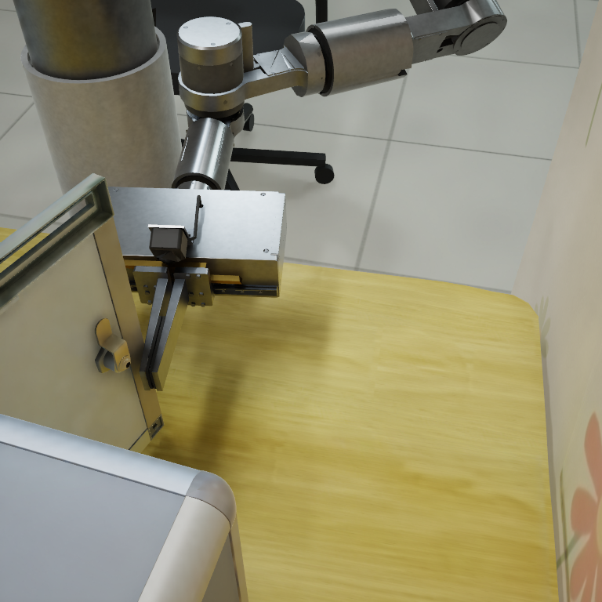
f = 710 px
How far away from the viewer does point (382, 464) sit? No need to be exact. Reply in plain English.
It's about 0.58 m away.
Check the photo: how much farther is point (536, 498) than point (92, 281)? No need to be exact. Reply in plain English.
0.12 m.
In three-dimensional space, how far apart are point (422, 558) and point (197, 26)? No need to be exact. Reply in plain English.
It's about 0.50 m.
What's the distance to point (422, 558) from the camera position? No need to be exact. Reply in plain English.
Roughly 0.52 m from the viewpoint.
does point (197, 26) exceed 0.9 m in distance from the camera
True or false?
false
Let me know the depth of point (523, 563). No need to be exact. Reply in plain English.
0.52 m from the camera.
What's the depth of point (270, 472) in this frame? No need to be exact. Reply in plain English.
About 0.58 m from the camera.
